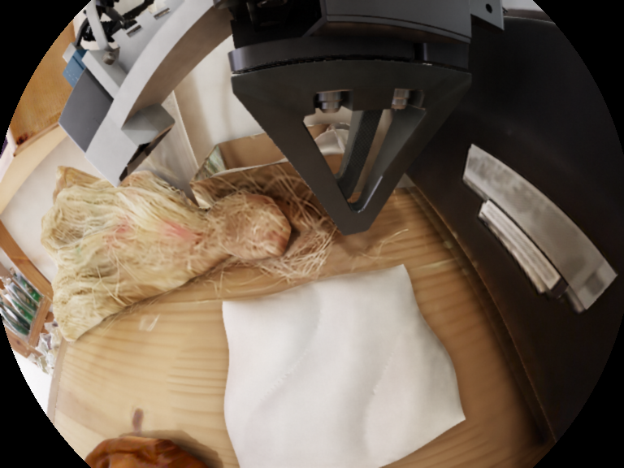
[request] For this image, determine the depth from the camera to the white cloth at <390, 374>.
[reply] 4 inches
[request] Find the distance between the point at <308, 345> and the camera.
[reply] 5 inches
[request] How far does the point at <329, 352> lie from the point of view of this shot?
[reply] 5 inches
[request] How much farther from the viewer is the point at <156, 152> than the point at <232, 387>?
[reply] 2 inches
